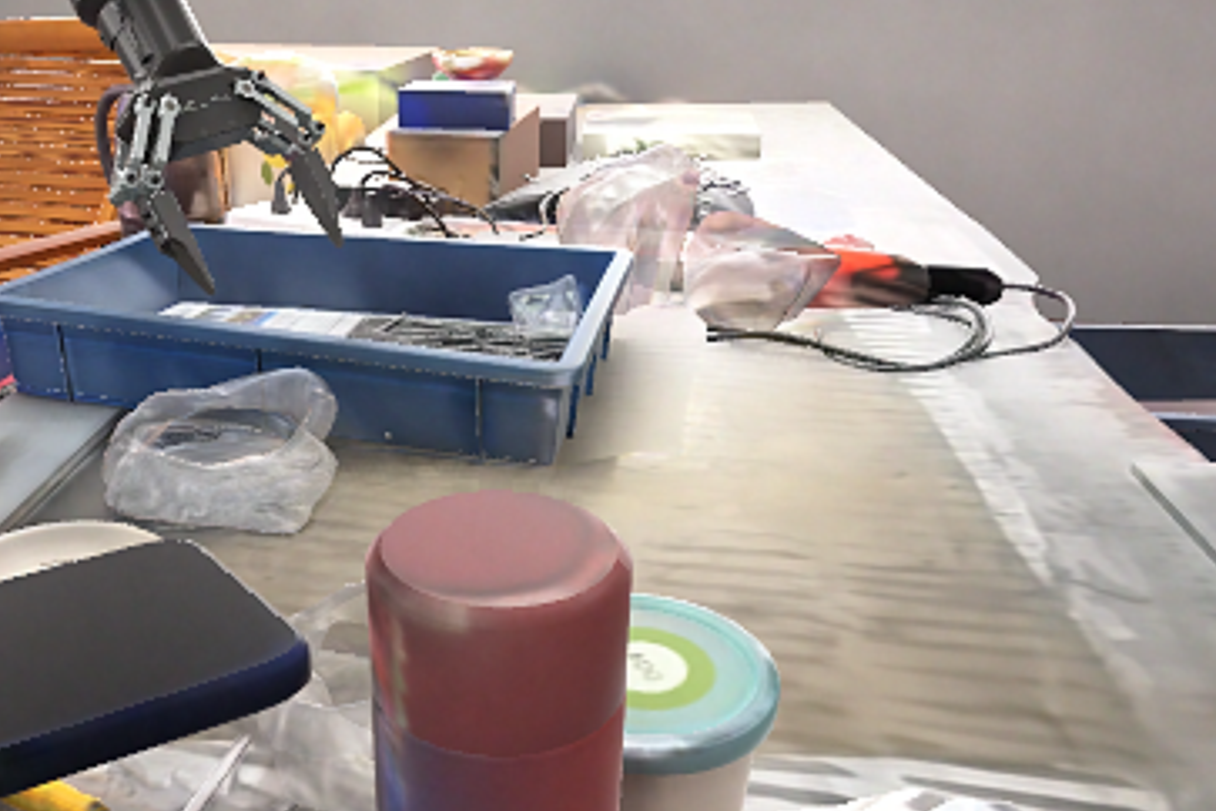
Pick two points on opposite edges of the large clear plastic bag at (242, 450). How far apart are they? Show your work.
Actual size ≈ 13.5 cm
Opposite edges: (108, 450), (328, 450)
Apparent size = 328 − 108 = 220 px
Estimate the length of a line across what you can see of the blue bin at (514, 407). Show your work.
Actual size ≈ 42.6 cm
Opposite edges: (0, 323), (605, 357)
Apparent size = √((605 − 0)² + (357 − 323)²) = 606 px
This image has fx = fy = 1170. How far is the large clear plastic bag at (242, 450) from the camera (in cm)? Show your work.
Distance = focal length × actual size ÷ apparent size = 1170 × 13.5 ÷ 220 = 71.8 cm
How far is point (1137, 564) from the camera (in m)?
0.616
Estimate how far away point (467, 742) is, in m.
0.265
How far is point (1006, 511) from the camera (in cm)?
67.6
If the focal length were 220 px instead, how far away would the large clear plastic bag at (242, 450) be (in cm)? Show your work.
Distance = focal length × actual size ÷ apparent size = 220 × 13.5 ÷ 220 = 13.5 cm
